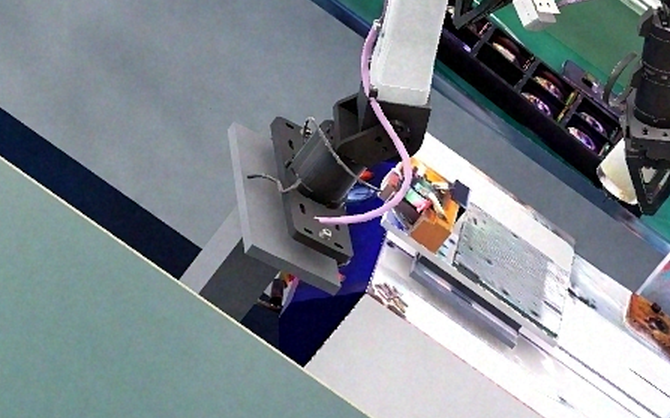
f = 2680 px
distance from camera to the spot at pixel (561, 86)? Give it in m.
approx. 3.29 m
distance from camera to the spot at pixel (318, 96)? Give it in m.
approx. 3.92 m
distance from camera to the spot at pixel (399, 334)? Give it in m.
approx. 2.79 m
